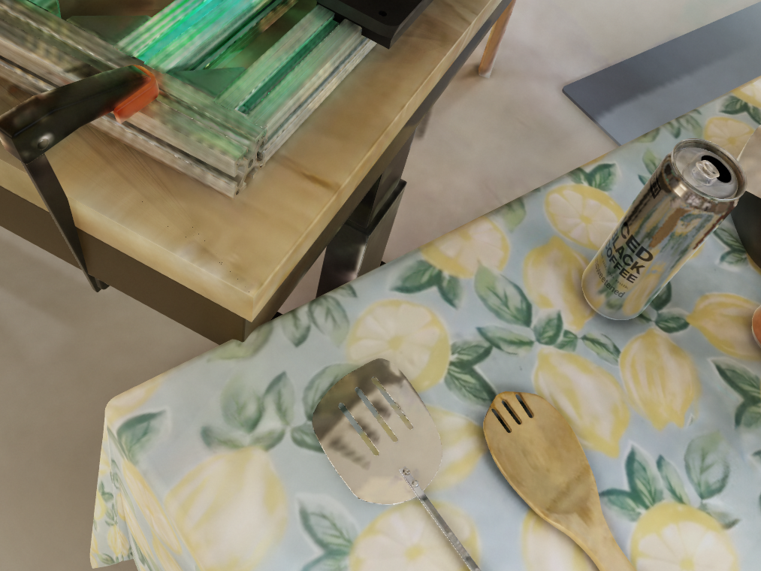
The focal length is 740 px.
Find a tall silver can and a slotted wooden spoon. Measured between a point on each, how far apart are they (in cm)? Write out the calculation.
Tall silver can: pixel (613, 285), depth ≈ 55.7 cm
Slotted wooden spoon: pixel (544, 477), depth ≈ 49.5 cm
Offset across the image ≈ 14.3 cm
Depth offset = 55.7 − 49.5 = 6.2 cm
Straight-line distance = √(offset across the image² + depth offset²) = √(14.3² + 6.2²) = 15.6 cm
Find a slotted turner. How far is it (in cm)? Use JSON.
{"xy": [403, 466], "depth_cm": 47.5}
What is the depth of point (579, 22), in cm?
217.9
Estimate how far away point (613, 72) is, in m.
2.063
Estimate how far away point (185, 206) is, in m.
0.464
